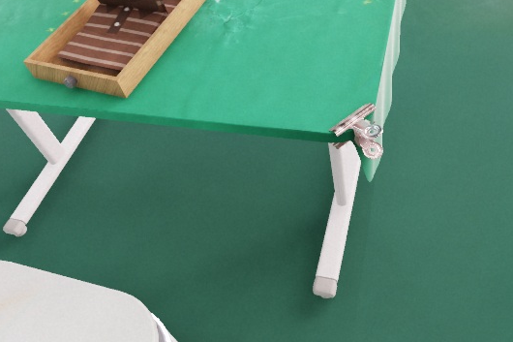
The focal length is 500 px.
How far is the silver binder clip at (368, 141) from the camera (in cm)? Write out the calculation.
Real span ≈ 7.2 cm
Edges: (349, 115), (379, 157)
Span in pixels = sqrt((379 - 349)^2 + (157 - 115)^2) = 52 px
Depth = focal length * real span / span in pixels = 500 * 7.2 / 52 = 69.2 cm
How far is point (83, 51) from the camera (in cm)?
88.7
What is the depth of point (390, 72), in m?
0.917
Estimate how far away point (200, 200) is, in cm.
148.1
